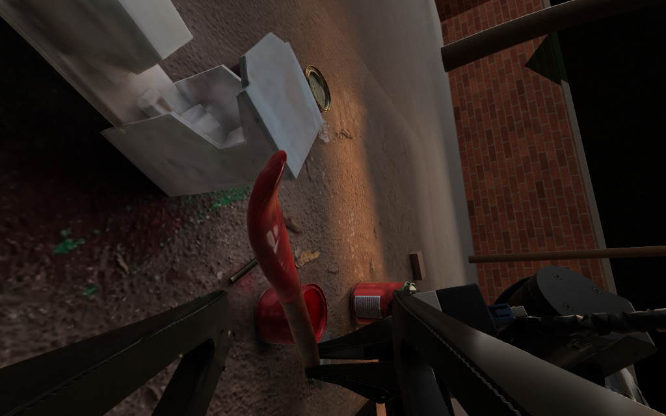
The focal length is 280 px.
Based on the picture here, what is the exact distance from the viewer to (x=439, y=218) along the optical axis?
5.796ft

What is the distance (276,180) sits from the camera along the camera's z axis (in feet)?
0.226

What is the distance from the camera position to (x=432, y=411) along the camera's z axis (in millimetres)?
62

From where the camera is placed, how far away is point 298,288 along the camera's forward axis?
0.124m

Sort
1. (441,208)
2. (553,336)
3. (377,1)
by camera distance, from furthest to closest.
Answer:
(441,208) > (377,1) > (553,336)

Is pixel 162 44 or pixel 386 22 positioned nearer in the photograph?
pixel 162 44

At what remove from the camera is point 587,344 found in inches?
6.96

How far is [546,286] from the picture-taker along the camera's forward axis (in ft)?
0.642

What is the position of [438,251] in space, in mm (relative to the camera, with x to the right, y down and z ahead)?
(596, 244, 1576)

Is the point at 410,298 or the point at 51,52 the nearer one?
the point at 410,298

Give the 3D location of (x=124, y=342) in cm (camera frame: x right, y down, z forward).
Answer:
(-3.4, 2.2, 4.5)

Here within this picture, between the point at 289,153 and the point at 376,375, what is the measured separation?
0.182m

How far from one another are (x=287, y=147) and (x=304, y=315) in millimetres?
136

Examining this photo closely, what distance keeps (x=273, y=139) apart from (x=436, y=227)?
1.543 metres

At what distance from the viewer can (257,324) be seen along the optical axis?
1.226 feet

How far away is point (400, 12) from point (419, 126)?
66.5 centimetres

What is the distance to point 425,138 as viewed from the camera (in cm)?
170.6
